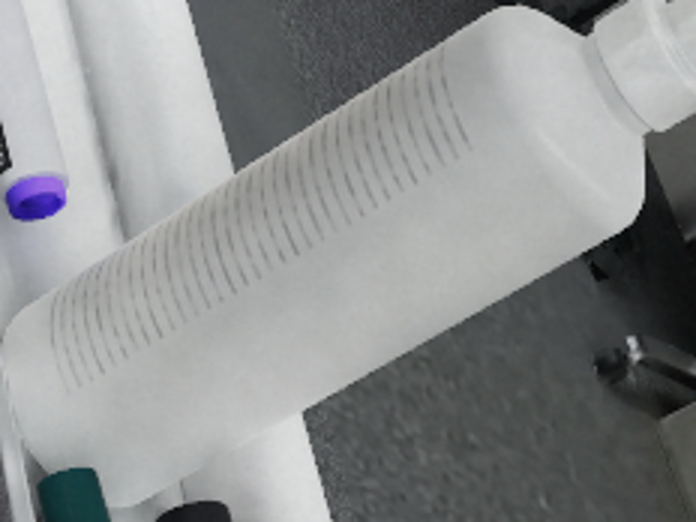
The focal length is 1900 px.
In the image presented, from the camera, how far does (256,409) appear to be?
0.412 meters

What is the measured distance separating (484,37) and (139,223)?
0.515 ft

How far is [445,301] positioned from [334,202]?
1.21 inches

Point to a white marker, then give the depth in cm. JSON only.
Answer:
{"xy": [22, 88], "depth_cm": 46.7}

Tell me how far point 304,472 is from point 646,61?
0.497 feet

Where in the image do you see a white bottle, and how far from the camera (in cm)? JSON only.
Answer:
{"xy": [361, 268], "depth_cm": 38.6}

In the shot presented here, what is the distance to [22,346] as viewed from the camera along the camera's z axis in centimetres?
42.7

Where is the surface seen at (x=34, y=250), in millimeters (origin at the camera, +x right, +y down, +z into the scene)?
(-77, -3, 466)

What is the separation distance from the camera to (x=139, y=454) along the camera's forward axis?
1.378 feet

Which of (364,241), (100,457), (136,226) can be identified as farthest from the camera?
(136,226)

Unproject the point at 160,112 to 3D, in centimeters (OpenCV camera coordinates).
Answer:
(-5.1, -4.0, 51.3)

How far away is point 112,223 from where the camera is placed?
50.1cm

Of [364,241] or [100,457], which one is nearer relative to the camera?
[364,241]

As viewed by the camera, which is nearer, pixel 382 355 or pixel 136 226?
pixel 382 355

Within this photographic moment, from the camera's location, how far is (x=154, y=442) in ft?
1.370

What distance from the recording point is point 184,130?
51.0 cm

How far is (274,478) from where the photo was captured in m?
0.464

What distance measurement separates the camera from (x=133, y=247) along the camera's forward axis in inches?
16.58

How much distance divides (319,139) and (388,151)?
0.067 feet
